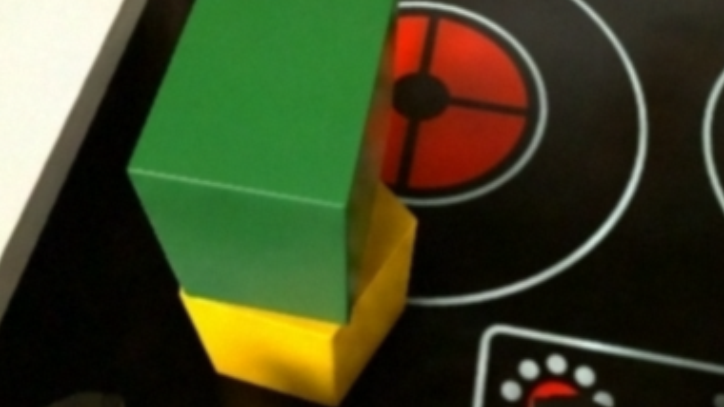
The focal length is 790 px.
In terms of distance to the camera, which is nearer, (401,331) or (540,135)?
(401,331)

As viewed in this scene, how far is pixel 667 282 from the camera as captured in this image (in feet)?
0.546

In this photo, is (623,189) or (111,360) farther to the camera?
(623,189)

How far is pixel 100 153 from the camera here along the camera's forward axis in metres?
0.181

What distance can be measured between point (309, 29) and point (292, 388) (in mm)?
76

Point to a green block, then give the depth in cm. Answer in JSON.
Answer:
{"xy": [317, 73], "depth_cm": 9.7}

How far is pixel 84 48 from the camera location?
20.2 centimetres

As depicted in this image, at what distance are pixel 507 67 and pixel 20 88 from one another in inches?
4.80

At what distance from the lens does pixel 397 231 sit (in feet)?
0.420

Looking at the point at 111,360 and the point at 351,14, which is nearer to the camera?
the point at 351,14

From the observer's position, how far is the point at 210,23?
0.101 meters

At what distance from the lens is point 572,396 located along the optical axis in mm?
103

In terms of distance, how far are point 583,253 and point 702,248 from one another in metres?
0.025

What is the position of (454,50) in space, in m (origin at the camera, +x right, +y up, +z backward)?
(0.023, 0.038, -0.197)

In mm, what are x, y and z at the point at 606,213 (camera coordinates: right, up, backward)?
(53, -2, -174)

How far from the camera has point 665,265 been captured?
168mm

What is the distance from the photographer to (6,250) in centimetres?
17.0

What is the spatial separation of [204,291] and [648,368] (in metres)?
0.091

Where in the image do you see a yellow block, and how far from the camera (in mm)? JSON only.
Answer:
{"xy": [256, 347], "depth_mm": 133}
